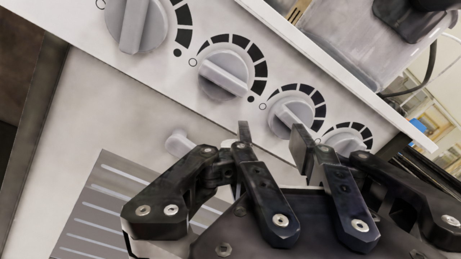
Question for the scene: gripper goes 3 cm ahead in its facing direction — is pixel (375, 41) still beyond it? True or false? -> true
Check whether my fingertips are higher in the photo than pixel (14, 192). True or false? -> True.
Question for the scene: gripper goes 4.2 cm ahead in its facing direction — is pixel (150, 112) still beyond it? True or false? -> false
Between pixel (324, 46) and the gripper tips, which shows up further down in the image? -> The gripper tips are further down in the image.
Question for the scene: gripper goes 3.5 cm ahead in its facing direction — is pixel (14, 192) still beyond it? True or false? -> false
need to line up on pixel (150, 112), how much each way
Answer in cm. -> Move the gripper 10.1 cm left and 0.4 cm up.
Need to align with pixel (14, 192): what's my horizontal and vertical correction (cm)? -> Move the gripper 24.6 cm left and 7.8 cm down.
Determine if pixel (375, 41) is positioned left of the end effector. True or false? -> false
